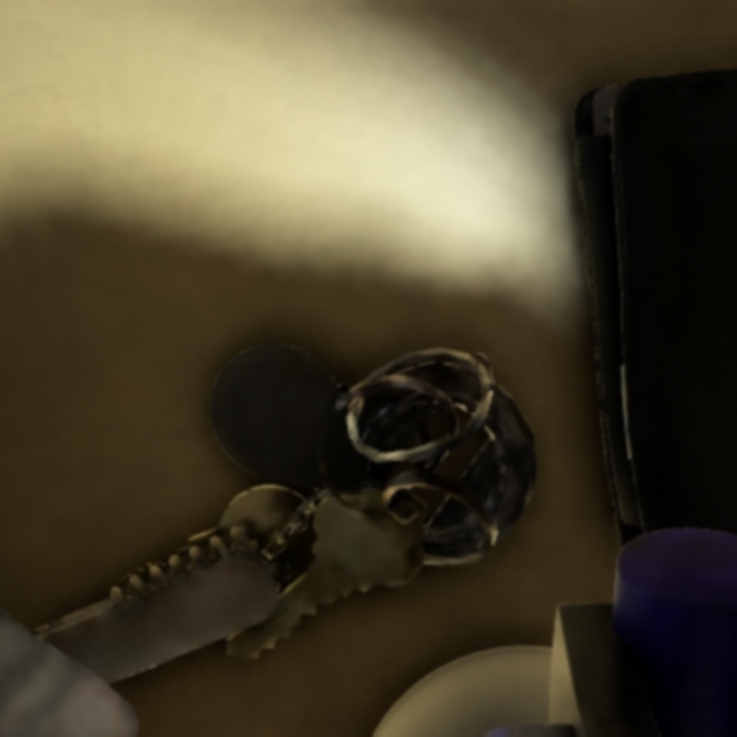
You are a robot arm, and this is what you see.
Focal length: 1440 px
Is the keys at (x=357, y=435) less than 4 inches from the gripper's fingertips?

no

